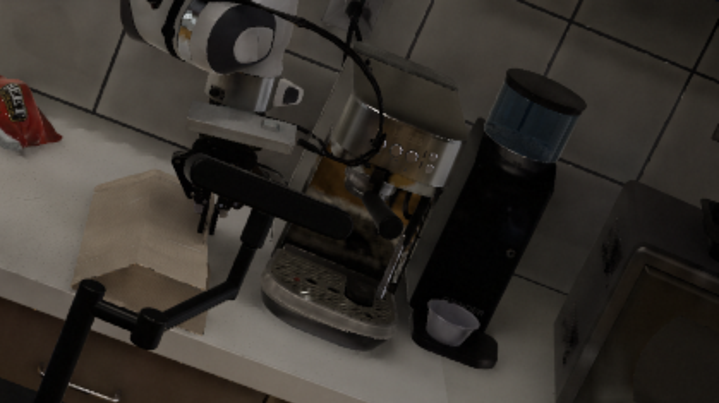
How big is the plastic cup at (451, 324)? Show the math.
True size ~ 6.1 cm
Opposite edges: (429, 313), (469, 334)
Size in pixels = sqrt((469 - 429)**2 + (334 - 313)**2) = 45 px
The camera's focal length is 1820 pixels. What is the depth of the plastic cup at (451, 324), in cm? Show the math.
Distance = focal length * true size / size in pixels = 1820 * 6.1 / 45 = 246.7 cm
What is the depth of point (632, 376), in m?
2.352
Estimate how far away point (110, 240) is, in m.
2.277
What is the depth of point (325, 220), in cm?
177.1
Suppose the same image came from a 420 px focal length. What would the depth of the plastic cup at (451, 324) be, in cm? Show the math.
Distance = focal length * true size / size in pixels = 420 * 6.1 / 45 = 56.9 cm
